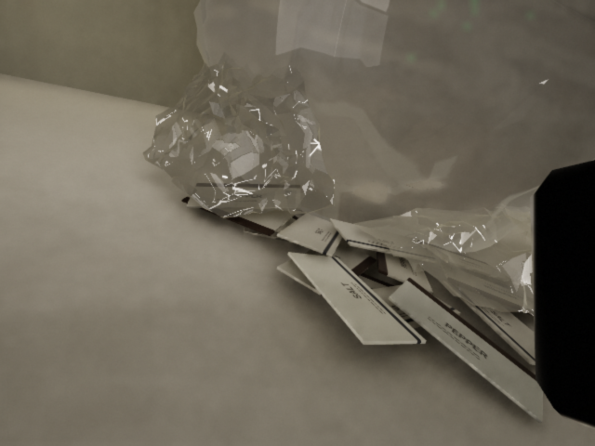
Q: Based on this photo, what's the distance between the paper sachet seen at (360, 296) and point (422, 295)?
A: 0.8 inches
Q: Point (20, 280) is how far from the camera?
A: 3.4 inches
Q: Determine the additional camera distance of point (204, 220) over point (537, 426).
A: 2.1 inches
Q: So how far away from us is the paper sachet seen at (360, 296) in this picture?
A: 3.7 inches
